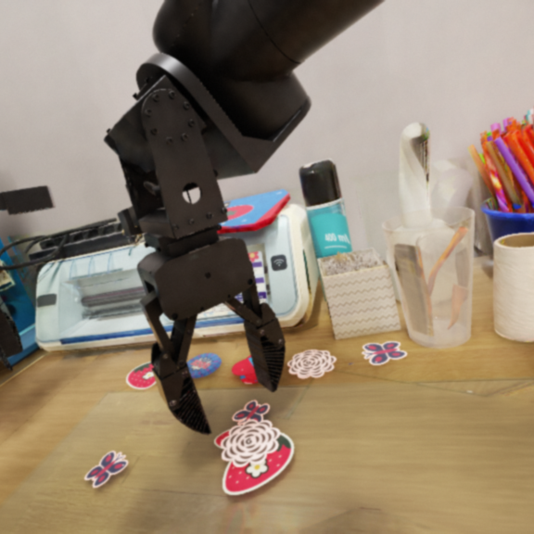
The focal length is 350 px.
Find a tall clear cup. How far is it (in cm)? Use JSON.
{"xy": [439, 246], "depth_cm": 33.8}
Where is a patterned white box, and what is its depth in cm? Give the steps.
Location: (365, 295)
Edges: (326, 300), (392, 287)
Span in pixels = √((392 - 326)² + (300 - 287)²) = 67 px
True span ≈ 8.1 cm
Depth = focal length × true span / span in pixels = 350 × 8.1 / 67 = 42.3 cm
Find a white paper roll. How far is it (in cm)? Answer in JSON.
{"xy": [527, 280], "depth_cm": 33.8}
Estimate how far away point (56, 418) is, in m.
0.450
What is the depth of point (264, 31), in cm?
22.4
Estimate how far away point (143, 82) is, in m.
0.260
